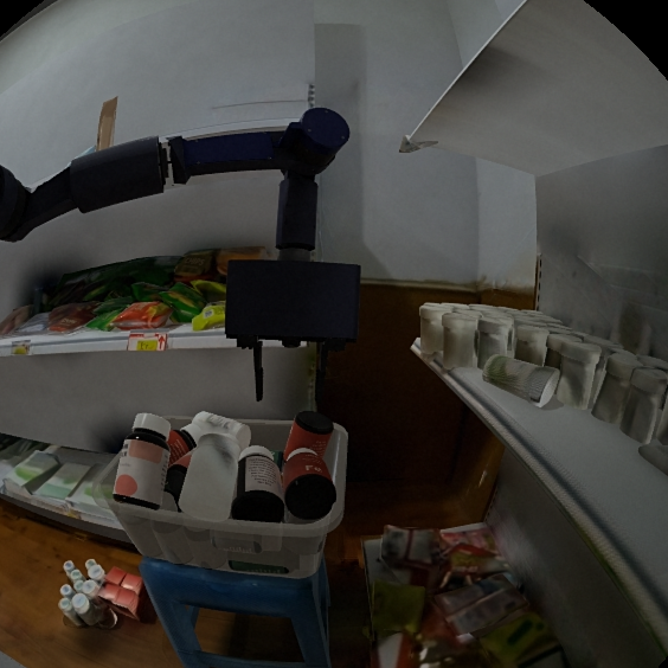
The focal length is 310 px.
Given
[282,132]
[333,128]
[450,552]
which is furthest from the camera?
[450,552]

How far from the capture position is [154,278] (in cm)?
75.5

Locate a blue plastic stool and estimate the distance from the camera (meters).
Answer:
[308, 597], 0.305 meters

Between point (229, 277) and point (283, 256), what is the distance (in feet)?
0.212

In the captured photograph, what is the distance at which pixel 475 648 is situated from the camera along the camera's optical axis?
0.320 m

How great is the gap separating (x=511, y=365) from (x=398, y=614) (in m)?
0.500

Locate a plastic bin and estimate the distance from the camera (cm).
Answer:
(299, 550), 29.2 cm

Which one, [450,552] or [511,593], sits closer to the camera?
[511,593]

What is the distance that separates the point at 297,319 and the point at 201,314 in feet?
1.132

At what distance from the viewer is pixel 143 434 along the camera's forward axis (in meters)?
0.296

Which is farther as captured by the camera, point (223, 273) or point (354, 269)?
point (223, 273)

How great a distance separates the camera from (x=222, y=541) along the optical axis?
285 mm

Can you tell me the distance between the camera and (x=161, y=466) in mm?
292

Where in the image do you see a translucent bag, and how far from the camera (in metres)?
(657, 453), 0.154 metres

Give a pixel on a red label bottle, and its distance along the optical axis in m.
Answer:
(306, 424), 0.415 m

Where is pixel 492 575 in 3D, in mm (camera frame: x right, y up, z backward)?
(370, -523, -493)

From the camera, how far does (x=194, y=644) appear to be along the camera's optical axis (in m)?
0.337

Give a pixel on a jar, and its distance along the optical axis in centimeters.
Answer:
(506,370), 31.3 centimeters

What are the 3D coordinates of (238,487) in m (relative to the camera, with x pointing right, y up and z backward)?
(-0.100, -0.161, -0.292)

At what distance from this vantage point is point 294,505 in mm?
303

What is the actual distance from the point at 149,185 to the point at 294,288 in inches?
7.43

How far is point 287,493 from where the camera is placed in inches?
11.92

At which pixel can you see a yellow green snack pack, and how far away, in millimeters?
[527,638], 293 millimeters
